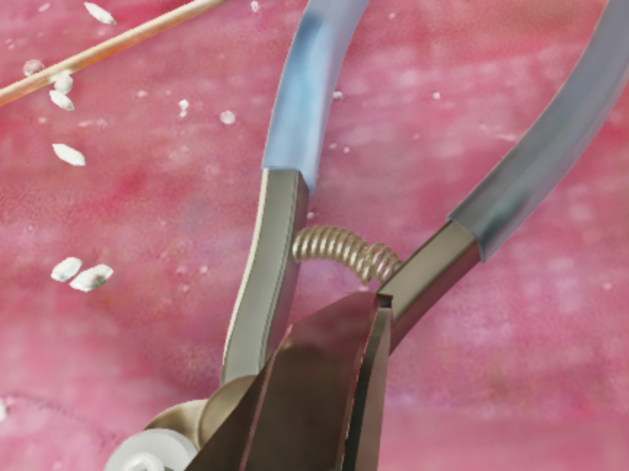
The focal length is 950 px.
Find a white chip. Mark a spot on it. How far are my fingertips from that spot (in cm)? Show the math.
Where the fingertips would meet: at (523, 313), depth ≈ 11.2 cm
White chip: at (86, 278), depth ≈ 23.2 cm
Forward = object depth − fingertip depth = 23.2 − 11.2 = 12.0 cm
Right of the fingertips ≈ -9.7 cm
Down from the fingertips ≈ 0.0 cm
Total distance = √(forward² + right² + down²) = √(12.0² + (-9.7)² + 0.0²) = 15.4 cm
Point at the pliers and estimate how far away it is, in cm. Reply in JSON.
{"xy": [318, 73], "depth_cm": 24.0}
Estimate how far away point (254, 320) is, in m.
0.209
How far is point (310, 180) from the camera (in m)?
0.231
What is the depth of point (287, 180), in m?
0.226
